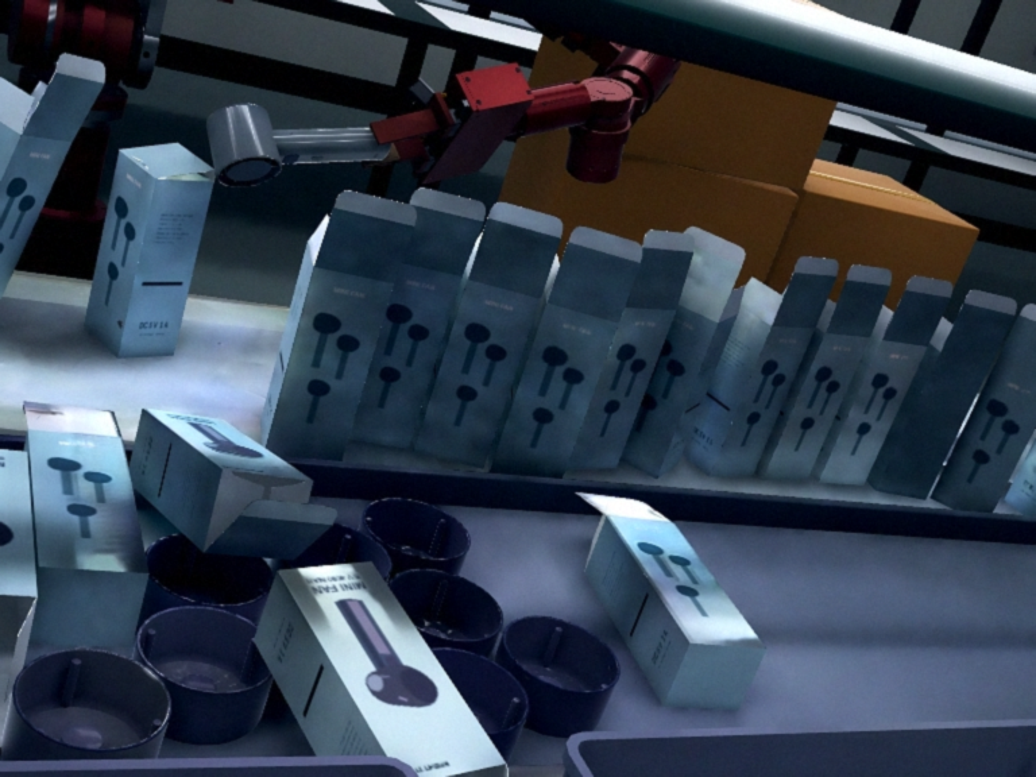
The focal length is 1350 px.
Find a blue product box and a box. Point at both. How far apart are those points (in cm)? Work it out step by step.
Blue product box: pixel (174, 216), depth ≈ 122.7 cm
Box: pixel (638, 541), depth ≈ 114.1 cm
Offset across the image ≈ 50.2 cm
Depth offset = 122.7 - 114.1 = 8.6 cm
Straight-line distance = √(offset across the image² + depth offset²) = √(50.2² + 8.6²) = 50.9 cm
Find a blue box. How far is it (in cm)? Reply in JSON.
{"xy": [220, 479], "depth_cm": 92.3}
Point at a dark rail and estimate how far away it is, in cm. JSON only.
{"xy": [545, 493], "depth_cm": 126.3}
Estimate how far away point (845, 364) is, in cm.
144.9
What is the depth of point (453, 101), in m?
1.303
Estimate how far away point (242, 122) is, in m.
1.220
